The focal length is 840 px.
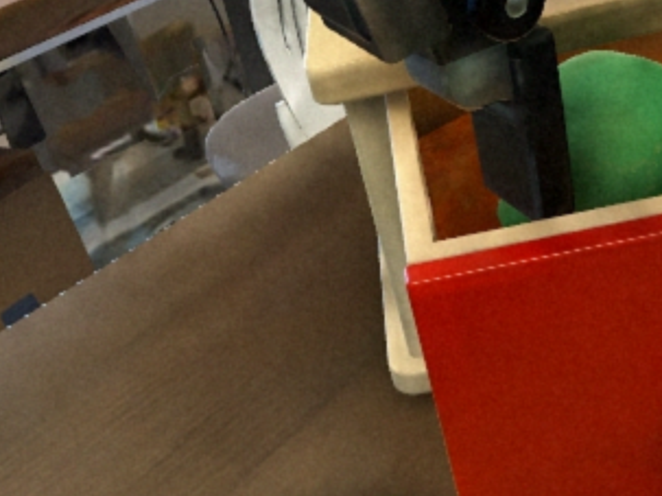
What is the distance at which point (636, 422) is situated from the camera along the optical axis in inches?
6.26

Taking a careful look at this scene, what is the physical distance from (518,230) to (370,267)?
179 mm

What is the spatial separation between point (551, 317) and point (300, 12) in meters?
0.694

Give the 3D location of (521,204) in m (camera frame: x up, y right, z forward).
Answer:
(0.008, 0.036, 0.159)

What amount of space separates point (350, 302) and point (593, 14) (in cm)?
14.8

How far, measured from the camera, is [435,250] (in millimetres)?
148

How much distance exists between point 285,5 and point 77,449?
58.8 cm

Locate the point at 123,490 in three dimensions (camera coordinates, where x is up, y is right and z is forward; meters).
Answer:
(-0.073, -0.063, 0.258)

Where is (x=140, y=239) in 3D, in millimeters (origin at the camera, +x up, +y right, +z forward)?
(21, -421, 1876)

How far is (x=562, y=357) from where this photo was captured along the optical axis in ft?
0.493

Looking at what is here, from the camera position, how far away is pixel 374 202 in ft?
0.754

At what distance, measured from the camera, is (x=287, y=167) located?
0.416 metres

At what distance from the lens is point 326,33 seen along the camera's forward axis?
22.1 centimetres

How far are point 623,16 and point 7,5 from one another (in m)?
0.192

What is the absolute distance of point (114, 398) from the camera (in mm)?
297

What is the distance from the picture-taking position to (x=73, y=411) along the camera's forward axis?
0.972ft

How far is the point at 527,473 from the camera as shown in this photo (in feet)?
0.545
